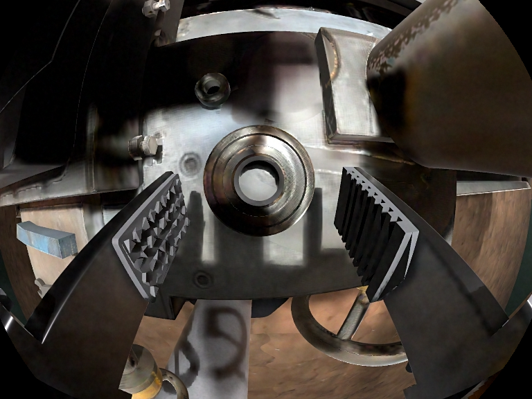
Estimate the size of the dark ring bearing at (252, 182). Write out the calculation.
Physical size ≈ 4.9 cm
Edges: (209, 205), (308, 155)
Size in the image = √((308 − 209)² + (205 − 155)²) = 111 px
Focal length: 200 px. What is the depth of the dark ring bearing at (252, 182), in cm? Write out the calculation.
Depth = focal length × physical size ÷ size in the image = 200 × 4.9 ÷ 111 = 8.8 cm
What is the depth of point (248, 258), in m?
0.112
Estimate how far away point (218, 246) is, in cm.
11.1
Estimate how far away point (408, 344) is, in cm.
2.8
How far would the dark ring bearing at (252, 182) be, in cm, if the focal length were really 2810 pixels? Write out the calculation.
Depth = focal length × physical size ÷ size in the image = 2810 × 4.9 ÷ 111 = 124.0 cm
